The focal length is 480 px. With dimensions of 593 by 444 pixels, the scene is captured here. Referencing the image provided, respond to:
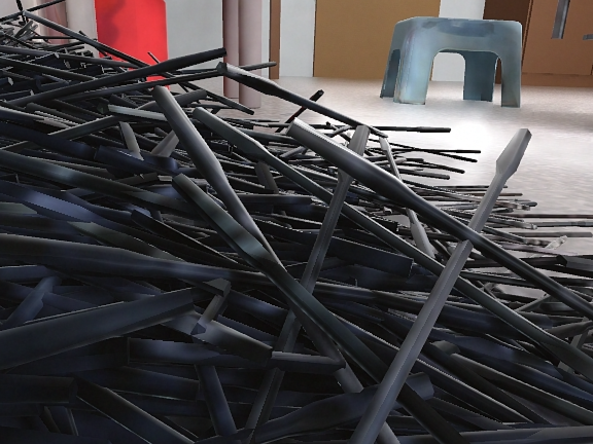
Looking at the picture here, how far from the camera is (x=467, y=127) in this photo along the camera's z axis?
72.1cm

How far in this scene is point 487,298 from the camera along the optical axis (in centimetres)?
9.4

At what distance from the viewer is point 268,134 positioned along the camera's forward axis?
0.161m

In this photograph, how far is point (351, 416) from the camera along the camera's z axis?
0.222 ft

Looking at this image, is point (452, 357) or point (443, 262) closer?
point (452, 357)

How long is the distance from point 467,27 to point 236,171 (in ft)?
3.706

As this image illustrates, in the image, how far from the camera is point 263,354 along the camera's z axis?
6.8 cm

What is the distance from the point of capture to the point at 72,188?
9.8 cm

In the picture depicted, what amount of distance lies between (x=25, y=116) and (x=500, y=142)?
0.563 m

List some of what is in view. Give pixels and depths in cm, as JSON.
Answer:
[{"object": "light blue plastic stool", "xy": [498, 42], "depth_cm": 112.0}]

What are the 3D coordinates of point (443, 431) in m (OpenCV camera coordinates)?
(0.020, 0.028, 0.064)

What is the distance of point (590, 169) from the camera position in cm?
44.3

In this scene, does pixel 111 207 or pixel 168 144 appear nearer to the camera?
pixel 111 207

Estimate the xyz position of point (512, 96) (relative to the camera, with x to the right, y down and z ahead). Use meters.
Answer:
(0.515, -0.301, 1.147)

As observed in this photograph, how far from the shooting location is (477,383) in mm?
86

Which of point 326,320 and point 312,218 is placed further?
point 312,218

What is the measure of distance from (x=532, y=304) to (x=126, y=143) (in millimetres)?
123
